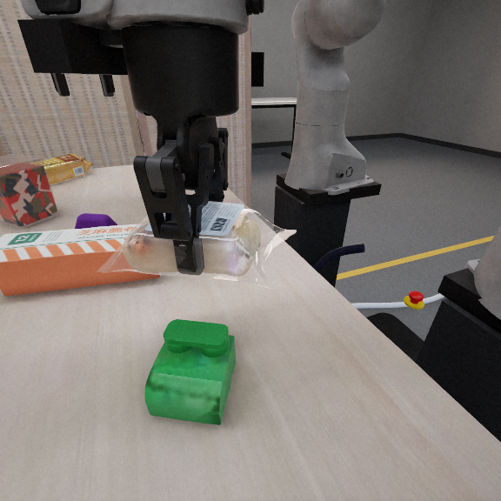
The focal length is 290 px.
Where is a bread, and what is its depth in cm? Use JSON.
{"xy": [243, 236], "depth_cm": 22.9}
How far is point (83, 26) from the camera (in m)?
0.17
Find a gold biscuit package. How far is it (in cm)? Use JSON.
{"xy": [73, 169], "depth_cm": 79.9}
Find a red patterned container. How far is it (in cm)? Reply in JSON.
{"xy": [25, 184], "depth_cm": 52.6}
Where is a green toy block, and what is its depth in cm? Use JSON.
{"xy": [181, 365], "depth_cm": 23.9}
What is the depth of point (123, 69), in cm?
21.6
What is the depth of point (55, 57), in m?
0.17
